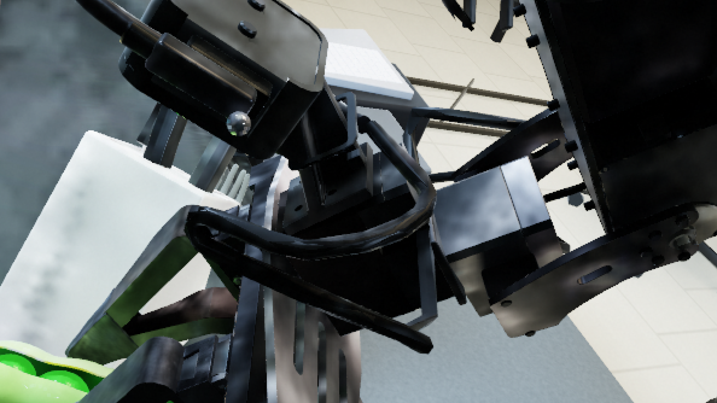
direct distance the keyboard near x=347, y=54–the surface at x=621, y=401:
1085 millimetres
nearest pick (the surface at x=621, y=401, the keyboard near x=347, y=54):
The keyboard near x=347, y=54
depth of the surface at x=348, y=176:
226 millimetres
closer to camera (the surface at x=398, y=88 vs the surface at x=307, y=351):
The surface at x=307, y=351
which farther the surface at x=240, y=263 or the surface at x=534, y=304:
The surface at x=534, y=304
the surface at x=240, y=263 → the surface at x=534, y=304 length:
108 millimetres
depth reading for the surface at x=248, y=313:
234 millimetres
